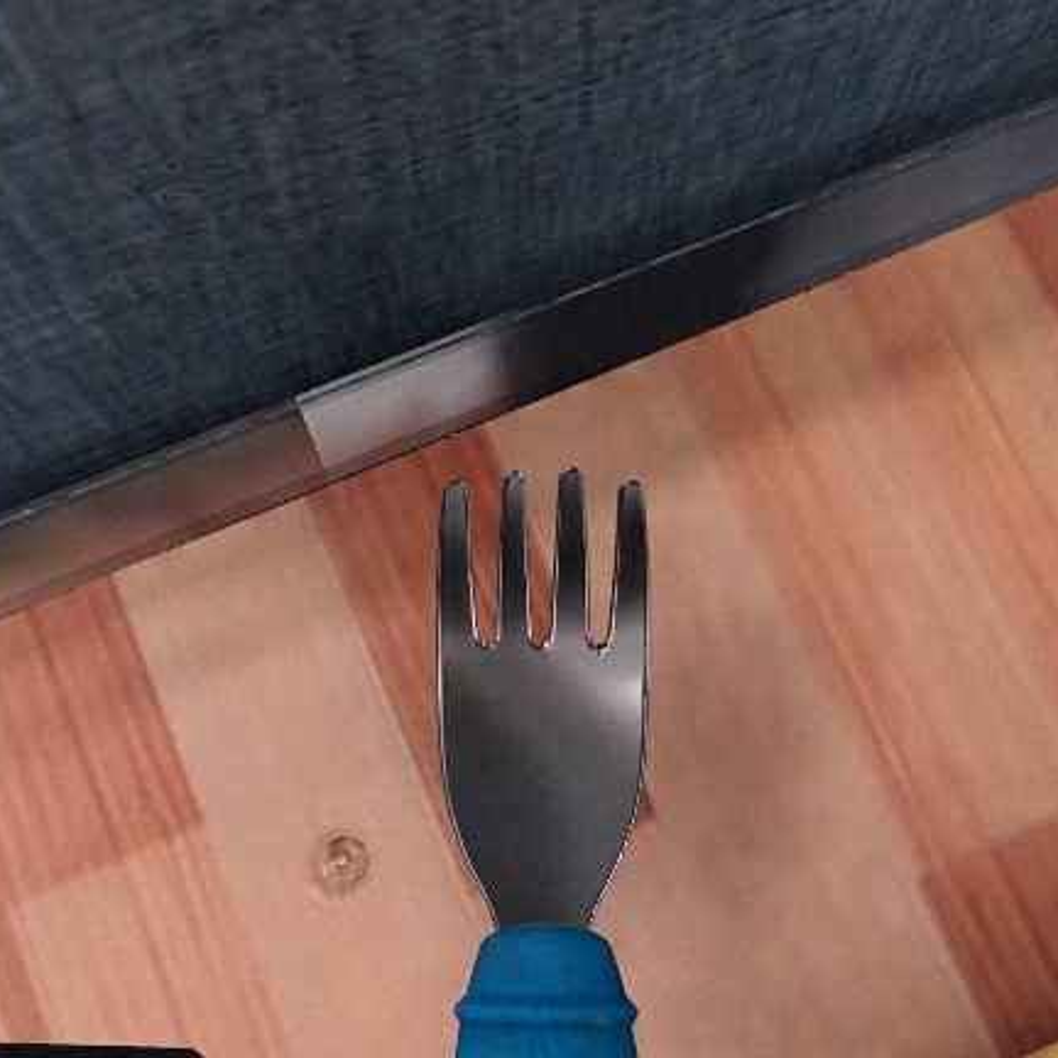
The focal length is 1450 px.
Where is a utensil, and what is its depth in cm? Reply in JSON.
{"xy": [559, 784], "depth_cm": 16.2}
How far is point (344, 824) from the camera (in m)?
0.212
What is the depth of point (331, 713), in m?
0.216
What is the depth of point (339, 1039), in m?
0.205
